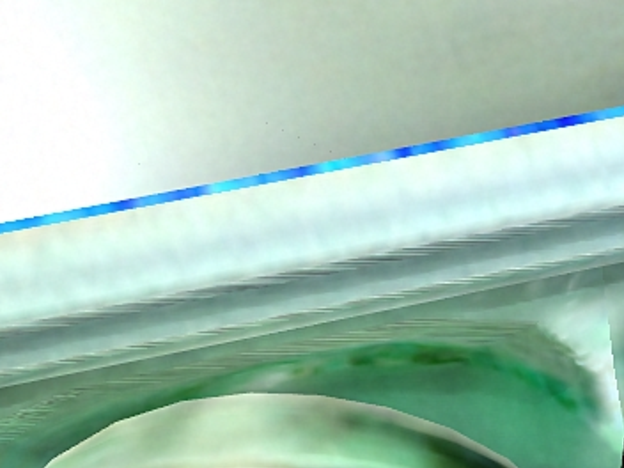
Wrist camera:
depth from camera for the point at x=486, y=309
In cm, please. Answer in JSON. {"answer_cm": 11.6}
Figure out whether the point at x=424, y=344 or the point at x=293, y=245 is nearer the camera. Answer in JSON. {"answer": "point at x=293, y=245"}
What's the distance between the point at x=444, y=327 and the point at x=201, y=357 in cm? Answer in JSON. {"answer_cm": 2.1}
